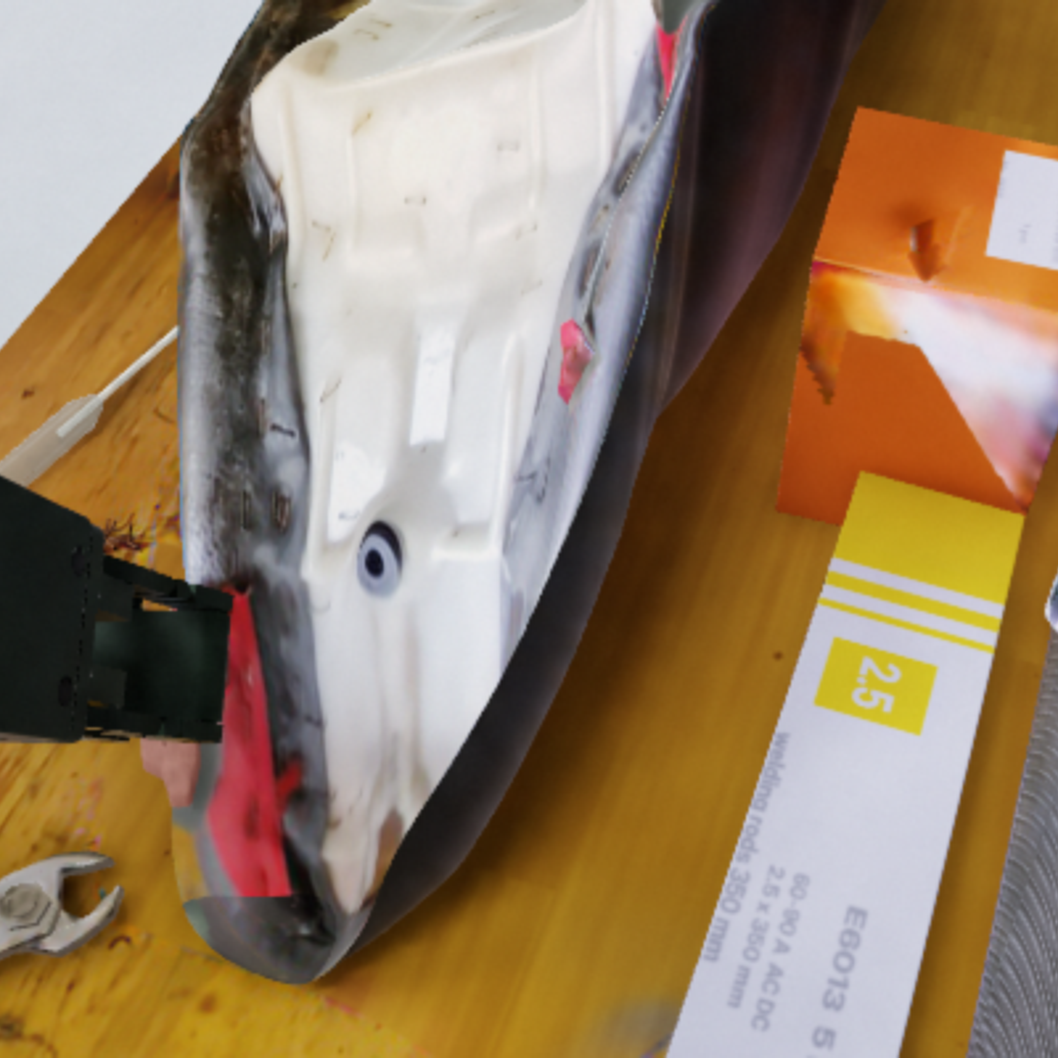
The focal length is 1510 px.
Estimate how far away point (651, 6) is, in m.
0.432
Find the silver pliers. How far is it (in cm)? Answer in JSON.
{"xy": [27, 892], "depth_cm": 45.9}
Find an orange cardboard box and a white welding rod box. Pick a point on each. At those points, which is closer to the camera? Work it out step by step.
Orange cardboard box: pixel (982, 387), depth ≈ 50.9 cm
White welding rod box: pixel (853, 964), depth ≈ 44.0 cm
Compare the depths: 44.0 < 50.9
Answer: white welding rod box
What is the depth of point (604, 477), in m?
0.404
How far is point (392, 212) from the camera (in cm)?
48.7
